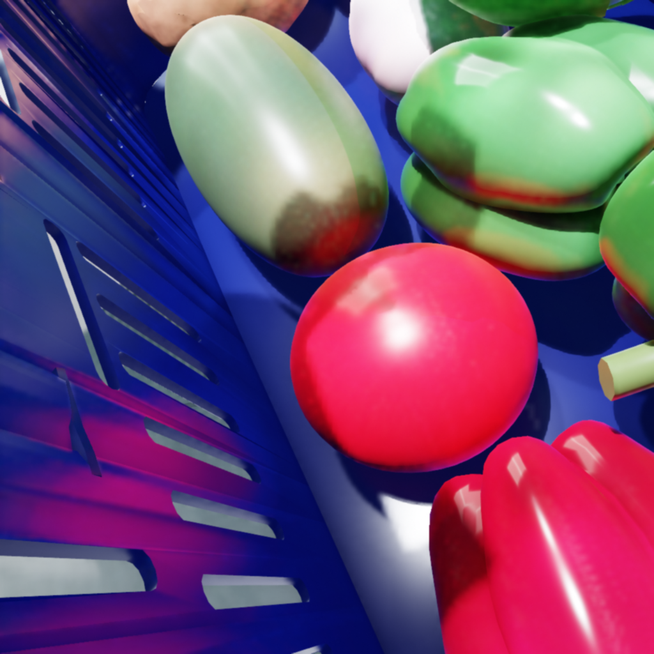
Query: Range to the red tomato @ x=419, y=366? Answer in a sentence.
Result: I'd say 0.15 m.
Query: What distance separates the surface at x=335, y=423 from the camera? Answer in a sentence.
Result: Its depth is about 0.16 m.
Query: Which is closer to where the photo was taken from, the green vegetable @ x=290, y=166 or the surface at x=218, y=629? Tell me briefly.
Result: Closer: the surface at x=218, y=629
Query: the surface at x=222, y=384 or the surface at x=462, y=566 nearer to camera
Answer in a sentence.
Result: The closer one is the surface at x=462, y=566.
Query: Of the surface at x=547, y=590 and the surface at x=527, y=285, which has the smaller depth? Answer in a sentence.
Result: The surface at x=547, y=590 is nearer the lens.
Query: Estimate the distance between the camera and the surface at x=285, y=433. Tell me briefly.
Result: Close to 0.21 m.
